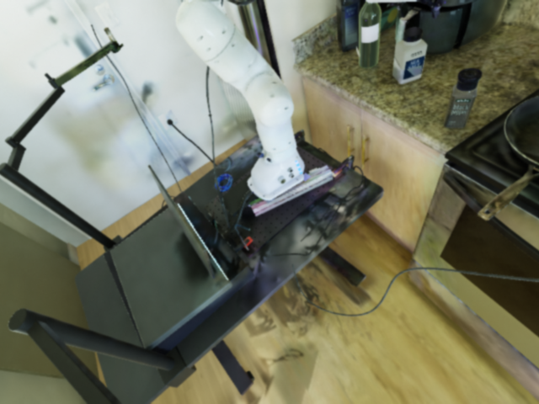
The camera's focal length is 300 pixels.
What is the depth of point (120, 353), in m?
0.68
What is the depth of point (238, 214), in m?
1.06
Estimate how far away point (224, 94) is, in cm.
223.3
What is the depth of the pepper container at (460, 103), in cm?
84.1
